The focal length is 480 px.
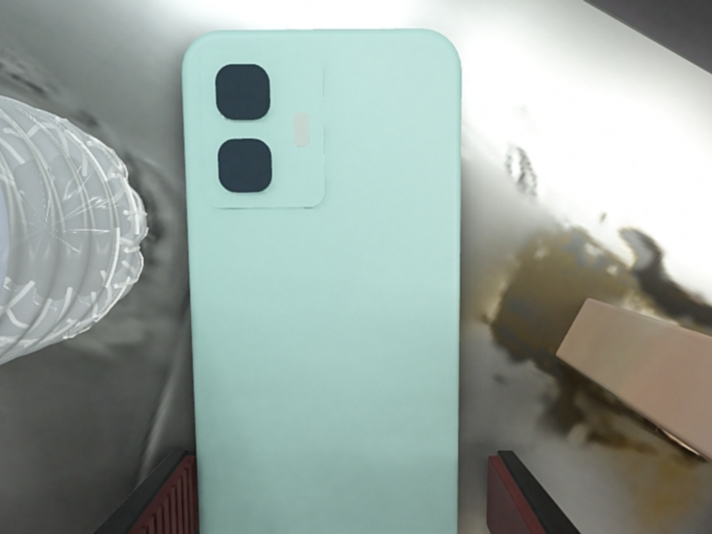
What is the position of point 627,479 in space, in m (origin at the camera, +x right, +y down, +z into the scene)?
(0.084, 0.065, 0.146)

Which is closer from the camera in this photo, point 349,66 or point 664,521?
point 349,66

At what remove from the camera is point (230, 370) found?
132 mm

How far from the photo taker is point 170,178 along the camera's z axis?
0.139 m

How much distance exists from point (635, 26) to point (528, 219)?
0.205 ft

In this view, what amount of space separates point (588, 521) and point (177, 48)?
7.38 inches

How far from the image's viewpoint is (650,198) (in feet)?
0.455

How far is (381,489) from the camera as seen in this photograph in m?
0.135

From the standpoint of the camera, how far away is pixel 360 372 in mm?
132

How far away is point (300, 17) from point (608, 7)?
0.287ft

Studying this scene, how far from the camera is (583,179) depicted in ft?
0.453

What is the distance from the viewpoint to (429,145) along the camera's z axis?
0.417ft

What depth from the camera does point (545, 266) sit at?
140 mm

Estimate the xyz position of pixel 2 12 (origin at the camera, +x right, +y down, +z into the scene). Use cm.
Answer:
(-10.0, -7.2, 13.5)

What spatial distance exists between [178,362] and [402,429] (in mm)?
69
